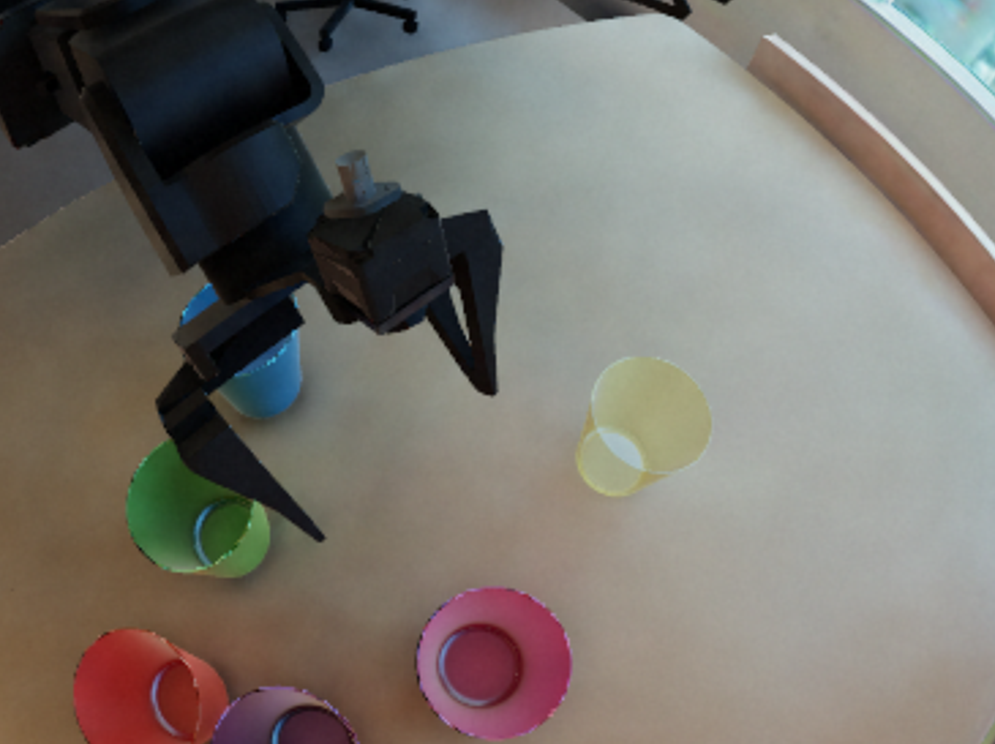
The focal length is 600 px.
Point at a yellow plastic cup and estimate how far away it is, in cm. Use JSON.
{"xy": [622, 448], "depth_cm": 43.3}
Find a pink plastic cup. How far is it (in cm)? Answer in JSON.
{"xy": [470, 671], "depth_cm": 35.3}
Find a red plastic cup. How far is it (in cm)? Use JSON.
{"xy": [156, 690], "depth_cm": 30.6}
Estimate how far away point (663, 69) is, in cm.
66.3
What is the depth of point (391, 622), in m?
0.358
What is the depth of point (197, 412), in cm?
18.9
